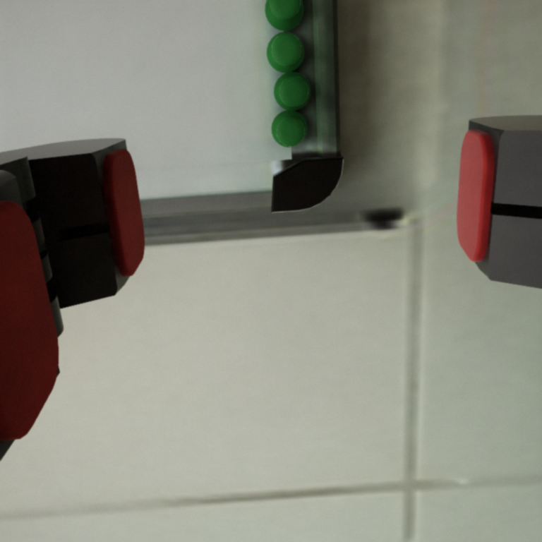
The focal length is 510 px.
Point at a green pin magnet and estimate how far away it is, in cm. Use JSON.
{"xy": [292, 123], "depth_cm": 20.3}
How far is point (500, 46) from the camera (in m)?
0.231
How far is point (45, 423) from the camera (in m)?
0.299
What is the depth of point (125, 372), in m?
0.287
